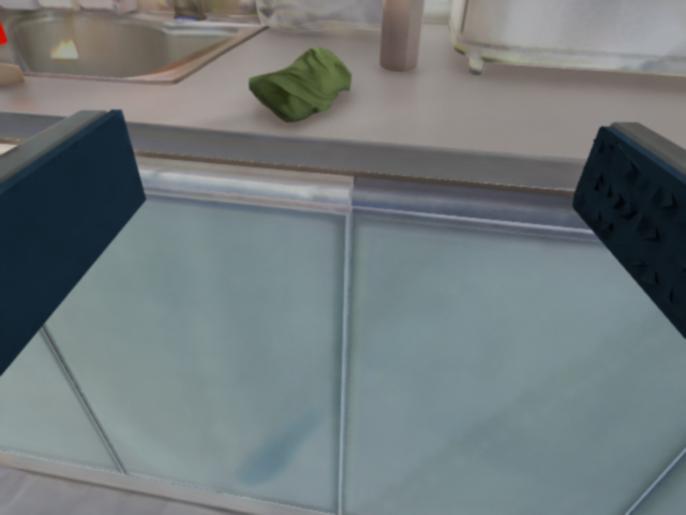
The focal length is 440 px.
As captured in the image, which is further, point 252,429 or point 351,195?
point 252,429

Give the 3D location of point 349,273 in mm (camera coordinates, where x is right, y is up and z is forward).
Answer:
(7, -15, 431)

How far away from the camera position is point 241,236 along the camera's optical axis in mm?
411

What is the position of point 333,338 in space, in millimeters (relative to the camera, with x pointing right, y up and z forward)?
(-10, -87, 473)

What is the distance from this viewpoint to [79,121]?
3.21 inches

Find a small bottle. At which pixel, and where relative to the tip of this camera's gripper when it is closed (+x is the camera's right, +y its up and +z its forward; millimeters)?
(397, 41), offset (53, 205, 364)

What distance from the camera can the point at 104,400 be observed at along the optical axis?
0.634 metres

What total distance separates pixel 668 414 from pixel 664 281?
0.509 m

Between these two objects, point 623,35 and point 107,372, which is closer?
point 623,35

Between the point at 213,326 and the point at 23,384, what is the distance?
1.231 feet

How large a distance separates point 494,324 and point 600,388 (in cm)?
14.1

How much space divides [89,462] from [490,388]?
70.8cm

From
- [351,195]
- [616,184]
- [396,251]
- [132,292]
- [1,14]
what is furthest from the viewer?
[1,14]

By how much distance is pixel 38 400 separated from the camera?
26.27 inches

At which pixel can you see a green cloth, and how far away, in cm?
(289, 104), 34.3 cm

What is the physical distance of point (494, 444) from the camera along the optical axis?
53.8 cm

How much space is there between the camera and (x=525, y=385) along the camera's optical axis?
1.530ft

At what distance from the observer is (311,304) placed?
448 mm

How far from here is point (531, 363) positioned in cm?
44.5
